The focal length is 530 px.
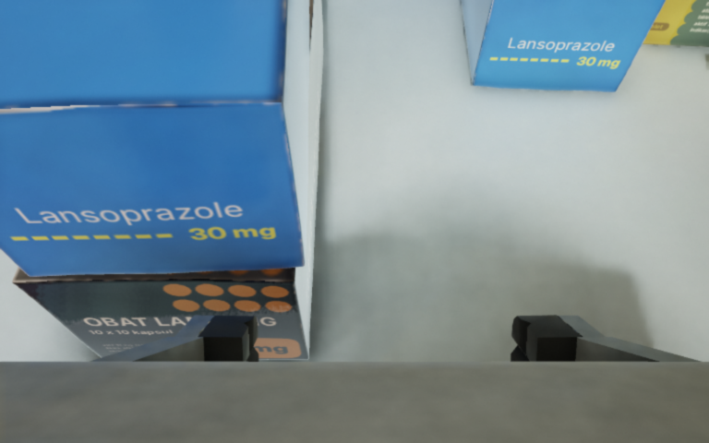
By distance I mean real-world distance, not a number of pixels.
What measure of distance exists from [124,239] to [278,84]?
0.060m

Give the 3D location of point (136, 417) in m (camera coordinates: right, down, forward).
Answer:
(-0.025, 0.023, 0.061)

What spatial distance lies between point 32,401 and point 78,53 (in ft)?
0.226

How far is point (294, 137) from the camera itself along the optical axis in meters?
0.118

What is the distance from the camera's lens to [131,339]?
6.94 inches

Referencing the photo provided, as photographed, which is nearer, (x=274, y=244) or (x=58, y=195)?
(x=58, y=195)

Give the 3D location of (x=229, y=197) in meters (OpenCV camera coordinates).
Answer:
(-0.028, -0.005, 0.117)

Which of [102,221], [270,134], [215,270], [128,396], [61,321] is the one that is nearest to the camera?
[128,396]

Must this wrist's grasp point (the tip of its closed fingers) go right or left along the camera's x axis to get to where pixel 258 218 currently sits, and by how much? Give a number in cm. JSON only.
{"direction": "left", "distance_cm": 3.0}

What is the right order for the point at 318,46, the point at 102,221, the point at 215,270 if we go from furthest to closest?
the point at 318,46, the point at 215,270, the point at 102,221

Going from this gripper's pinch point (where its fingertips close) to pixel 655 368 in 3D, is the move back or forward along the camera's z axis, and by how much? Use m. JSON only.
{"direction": "back", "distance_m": 0.058}

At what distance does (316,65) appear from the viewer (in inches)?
9.31

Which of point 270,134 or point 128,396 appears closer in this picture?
point 128,396

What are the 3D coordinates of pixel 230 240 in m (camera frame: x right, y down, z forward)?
(-0.031, 0.005, 0.131)

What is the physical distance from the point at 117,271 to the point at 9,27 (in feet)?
0.208

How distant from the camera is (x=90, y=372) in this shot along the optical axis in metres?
0.072

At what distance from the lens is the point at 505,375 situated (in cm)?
7.1

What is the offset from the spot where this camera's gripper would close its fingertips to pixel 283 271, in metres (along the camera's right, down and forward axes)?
(-0.027, -0.016, 0.014)

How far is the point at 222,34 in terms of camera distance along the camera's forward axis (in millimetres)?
107

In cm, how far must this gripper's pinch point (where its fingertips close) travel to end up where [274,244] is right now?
3.7

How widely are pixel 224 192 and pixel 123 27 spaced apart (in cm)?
3.9

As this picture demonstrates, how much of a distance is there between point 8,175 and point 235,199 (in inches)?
1.80

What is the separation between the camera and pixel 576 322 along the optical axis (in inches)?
4.70

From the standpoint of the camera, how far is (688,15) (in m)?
0.280

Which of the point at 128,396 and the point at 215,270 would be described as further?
the point at 215,270

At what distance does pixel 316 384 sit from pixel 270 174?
0.055 meters

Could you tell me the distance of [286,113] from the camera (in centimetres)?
10.2
